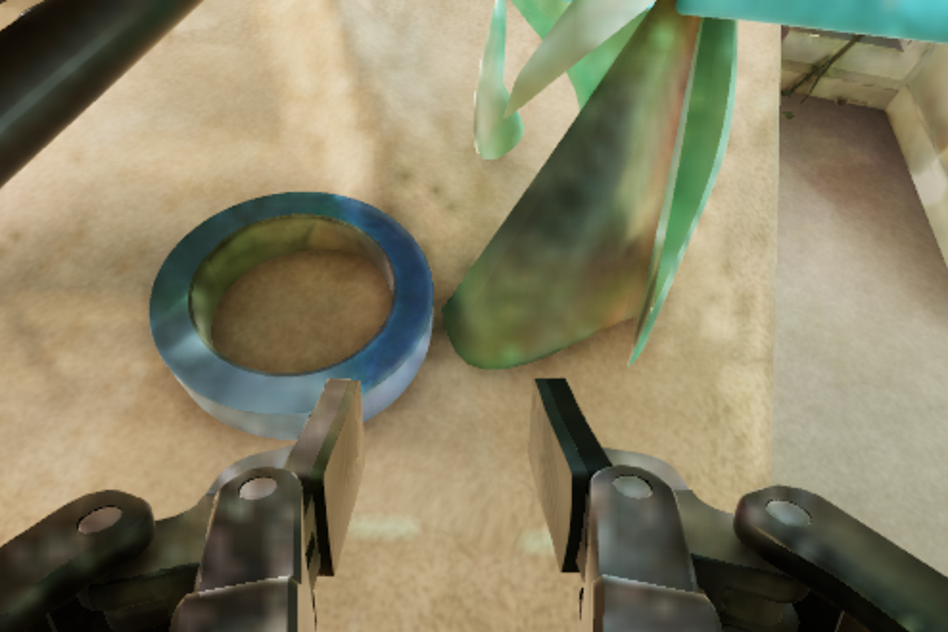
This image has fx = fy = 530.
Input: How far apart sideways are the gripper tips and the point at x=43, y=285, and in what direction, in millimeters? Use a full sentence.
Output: I need to move sideways to line up with the point at x=43, y=285, and the move is 176 mm to the left.
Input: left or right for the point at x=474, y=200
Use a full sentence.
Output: Measured against the claw, the point at x=474, y=200 lies right.
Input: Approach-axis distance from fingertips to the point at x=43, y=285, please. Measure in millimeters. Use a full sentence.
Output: Counting only the direction the gripper points, the point at x=43, y=285 is ahead of the jaw tips by 115 mm.
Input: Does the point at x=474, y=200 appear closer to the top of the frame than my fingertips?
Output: Yes.
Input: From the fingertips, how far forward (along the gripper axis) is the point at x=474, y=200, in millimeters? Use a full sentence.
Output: Along the tool axis, the point at x=474, y=200 sits beyond the tool tip by 169 mm.
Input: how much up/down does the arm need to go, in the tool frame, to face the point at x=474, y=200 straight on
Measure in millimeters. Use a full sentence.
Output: In the gripper's frame, the point at x=474, y=200 sits relative to its pointing line, up or down, at 28 mm up.
